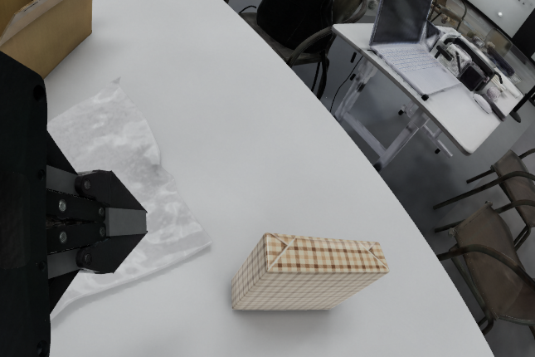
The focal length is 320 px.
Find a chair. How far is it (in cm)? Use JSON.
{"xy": [515, 300], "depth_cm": 92.4}
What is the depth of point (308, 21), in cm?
112.5
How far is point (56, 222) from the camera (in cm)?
9.7
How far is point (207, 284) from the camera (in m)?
0.30
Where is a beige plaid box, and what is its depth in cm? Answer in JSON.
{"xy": [298, 273], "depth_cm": 21.5}
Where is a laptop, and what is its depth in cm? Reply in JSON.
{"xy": [395, 32], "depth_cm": 90.8}
